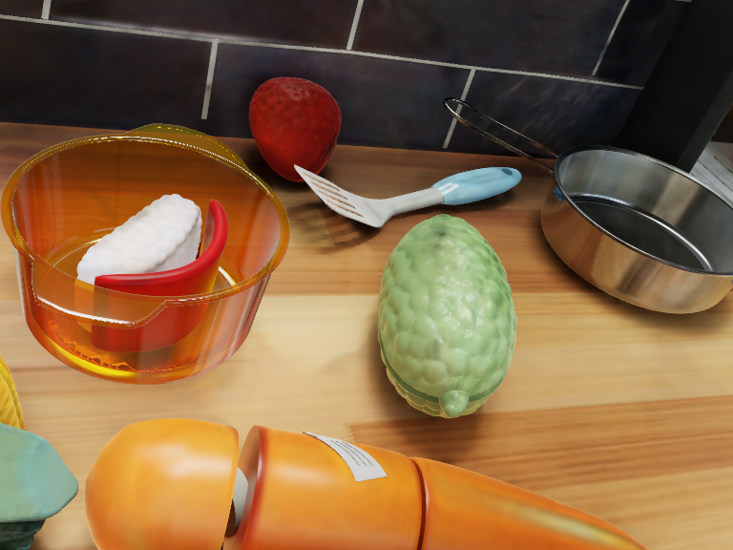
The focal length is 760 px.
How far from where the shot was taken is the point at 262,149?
32.3 cm

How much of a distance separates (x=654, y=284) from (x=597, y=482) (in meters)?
0.103

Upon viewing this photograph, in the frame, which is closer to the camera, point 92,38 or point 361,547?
point 361,547

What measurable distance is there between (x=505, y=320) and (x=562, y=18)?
0.635ft

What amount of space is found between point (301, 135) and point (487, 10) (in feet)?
0.353

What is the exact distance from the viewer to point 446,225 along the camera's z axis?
26.2 centimetres

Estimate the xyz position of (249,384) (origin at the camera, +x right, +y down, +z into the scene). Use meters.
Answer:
(-0.037, 0.034, 0.237)

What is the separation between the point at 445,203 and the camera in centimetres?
34.6

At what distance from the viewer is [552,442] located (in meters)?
0.254

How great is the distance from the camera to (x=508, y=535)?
18.5cm

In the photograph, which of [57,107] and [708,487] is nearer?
[708,487]

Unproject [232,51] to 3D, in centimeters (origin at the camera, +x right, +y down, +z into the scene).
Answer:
(-5.7, -9.5, 32.1)

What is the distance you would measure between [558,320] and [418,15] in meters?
0.146

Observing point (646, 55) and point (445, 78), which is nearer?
point (445, 78)

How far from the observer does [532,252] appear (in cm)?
34.1

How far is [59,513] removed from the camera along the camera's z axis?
18.7cm

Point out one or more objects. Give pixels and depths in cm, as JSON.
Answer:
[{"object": "silver metal pan", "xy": [659, 215], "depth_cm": 38.9}, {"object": "red fruit", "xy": [299, 118], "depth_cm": 31.0}, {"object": "spatula", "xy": [381, 209], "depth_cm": 32.8}]

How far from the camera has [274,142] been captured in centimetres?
31.5
